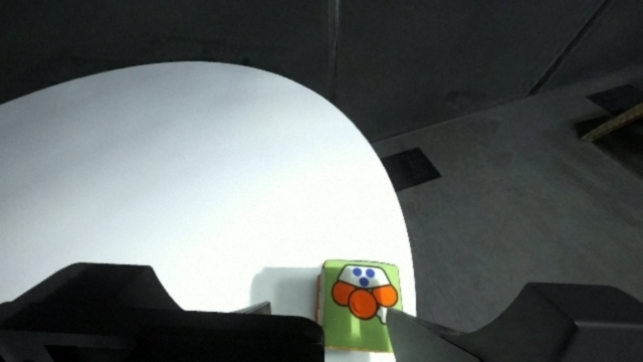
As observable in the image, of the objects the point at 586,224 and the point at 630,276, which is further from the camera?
the point at 586,224

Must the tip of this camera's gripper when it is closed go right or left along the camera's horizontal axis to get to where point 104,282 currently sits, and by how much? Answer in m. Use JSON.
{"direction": "left", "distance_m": 0.048}

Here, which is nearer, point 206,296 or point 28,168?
point 206,296

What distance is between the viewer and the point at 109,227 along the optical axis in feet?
1.169

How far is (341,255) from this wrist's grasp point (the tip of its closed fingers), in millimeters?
181

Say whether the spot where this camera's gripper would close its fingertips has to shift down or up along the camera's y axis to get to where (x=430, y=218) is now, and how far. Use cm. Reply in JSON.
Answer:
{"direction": "down", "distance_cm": 10.5}

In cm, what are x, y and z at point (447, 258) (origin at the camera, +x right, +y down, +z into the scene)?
(56.7, 35.0, 103.5)

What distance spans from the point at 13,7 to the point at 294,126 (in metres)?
0.728

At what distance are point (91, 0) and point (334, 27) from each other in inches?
27.20

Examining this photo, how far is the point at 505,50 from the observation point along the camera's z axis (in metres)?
1.200

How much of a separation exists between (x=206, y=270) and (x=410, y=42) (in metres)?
1.090

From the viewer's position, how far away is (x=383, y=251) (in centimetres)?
32.8

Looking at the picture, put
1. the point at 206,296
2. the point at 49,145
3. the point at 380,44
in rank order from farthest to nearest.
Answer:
the point at 380,44
the point at 49,145
the point at 206,296

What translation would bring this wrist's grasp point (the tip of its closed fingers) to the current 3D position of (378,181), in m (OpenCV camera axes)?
(0.094, -0.082, 0.249)

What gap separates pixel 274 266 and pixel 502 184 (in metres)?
1.410

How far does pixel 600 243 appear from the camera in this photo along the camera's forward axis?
3.487 feet

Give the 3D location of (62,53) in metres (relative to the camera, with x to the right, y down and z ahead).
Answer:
(-0.707, -0.347, 0.629)

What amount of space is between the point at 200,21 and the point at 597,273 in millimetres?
1794

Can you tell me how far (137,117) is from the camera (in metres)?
0.504

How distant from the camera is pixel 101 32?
2.036 ft

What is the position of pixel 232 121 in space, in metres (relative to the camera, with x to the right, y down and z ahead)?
(-0.190, -0.128, 0.491)

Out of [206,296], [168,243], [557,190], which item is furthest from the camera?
[557,190]

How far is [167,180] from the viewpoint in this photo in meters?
0.406

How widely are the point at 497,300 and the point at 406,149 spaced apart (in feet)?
2.782

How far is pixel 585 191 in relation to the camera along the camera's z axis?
1220 mm

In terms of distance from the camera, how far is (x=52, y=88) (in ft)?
1.871

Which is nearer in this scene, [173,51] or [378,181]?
[378,181]
